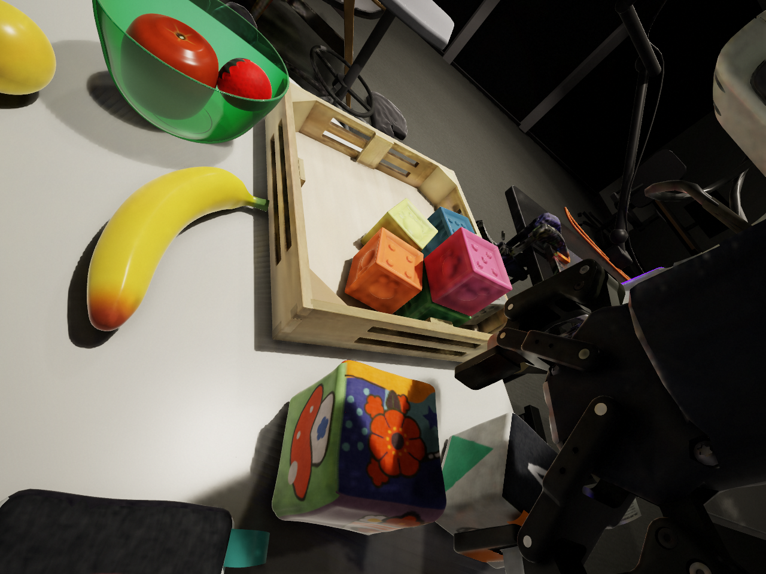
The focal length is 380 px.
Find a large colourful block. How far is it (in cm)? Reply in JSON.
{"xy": [346, 460], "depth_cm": 19.2}
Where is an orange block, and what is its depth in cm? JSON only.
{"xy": [381, 262], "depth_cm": 33.4}
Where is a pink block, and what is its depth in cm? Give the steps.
Location: (464, 284)
Edge pixels: (443, 241), (486, 306)
Span in pixels = sqrt((486 - 443)**2 + (306 - 241)**2) = 78 px
True span ~ 7.4 cm
Depth = focal length * true span / span in pixels = 380 * 7.4 / 78 = 36.1 cm
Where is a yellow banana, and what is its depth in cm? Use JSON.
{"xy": [173, 205], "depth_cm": 26.0}
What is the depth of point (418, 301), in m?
0.371
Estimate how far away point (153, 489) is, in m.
0.201
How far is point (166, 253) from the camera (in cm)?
27.9
